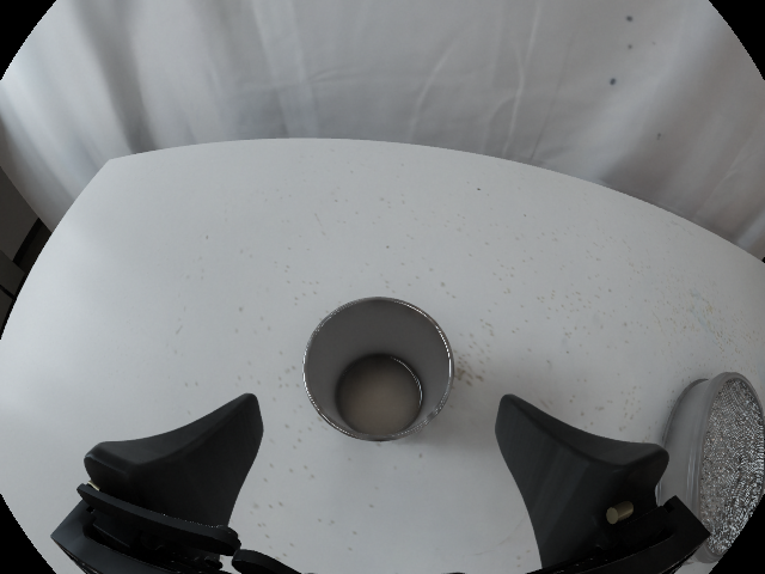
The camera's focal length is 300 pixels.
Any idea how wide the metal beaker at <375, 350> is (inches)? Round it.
3 inches.
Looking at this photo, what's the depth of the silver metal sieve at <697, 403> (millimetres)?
146 millimetres.
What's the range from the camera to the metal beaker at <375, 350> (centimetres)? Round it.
21 centimetres.
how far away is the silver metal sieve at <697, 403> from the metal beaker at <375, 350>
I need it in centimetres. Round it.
30 centimetres.
